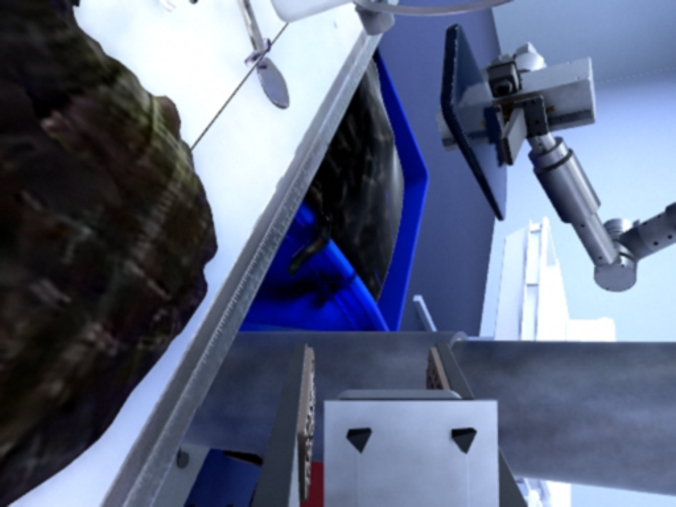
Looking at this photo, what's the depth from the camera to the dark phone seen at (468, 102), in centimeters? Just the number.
37.1

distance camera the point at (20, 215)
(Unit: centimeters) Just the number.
24.2

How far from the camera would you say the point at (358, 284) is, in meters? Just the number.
1.161

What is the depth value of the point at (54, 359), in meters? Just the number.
0.250

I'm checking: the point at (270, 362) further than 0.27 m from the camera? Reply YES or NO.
YES.

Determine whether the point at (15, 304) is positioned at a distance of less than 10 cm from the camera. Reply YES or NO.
NO.

